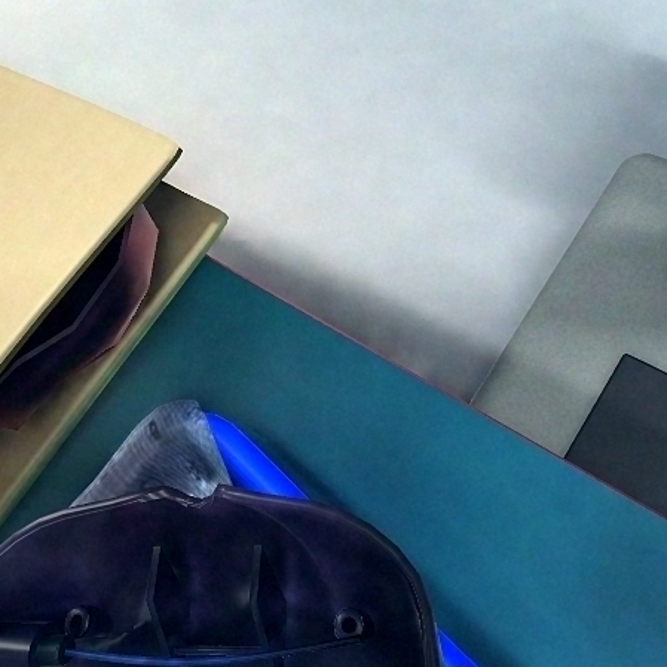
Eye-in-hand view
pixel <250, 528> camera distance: 136 millimeters.
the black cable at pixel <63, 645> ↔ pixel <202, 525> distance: 31 millimeters.
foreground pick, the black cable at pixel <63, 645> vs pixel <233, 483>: The black cable at pixel <63, 645>.
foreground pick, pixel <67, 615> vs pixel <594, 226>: Pixel <67, 615>.
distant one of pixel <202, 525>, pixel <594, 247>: Pixel <594, 247>.
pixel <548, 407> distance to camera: 826 millimeters.
